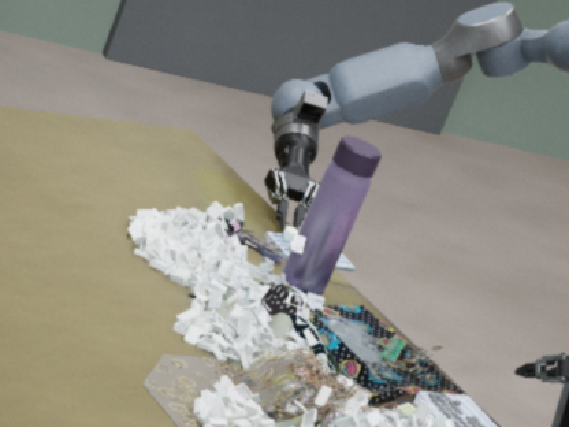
### Report the depth value at the point at x=368, y=175. Use cm. Leave out the unit.
359

### The point at x=342, y=367 and the point at x=293, y=118: which is further from the camera?
point at x=293, y=118

### I'd like the distance from the camera to the purple flask at x=337, y=214. Use cm. Leave out the unit.
360

### please estimate depth for the point at x=421, y=382
Use cm. Leave out the unit.
351

### Depth to the point at x=337, y=158, please. Use cm. Leave out the unit.
359

### So how far away from us is the point at x=304, y=233 in this picture in cm? Leave out the unit.
363

### Report the depth value at the point at x=300, y=184. Use cm. Leave out the unit.
389

### Q: distance between the point at x=342, y=367 and the purple flask at x=337, y=214 in cm? Leave out the unit.
29

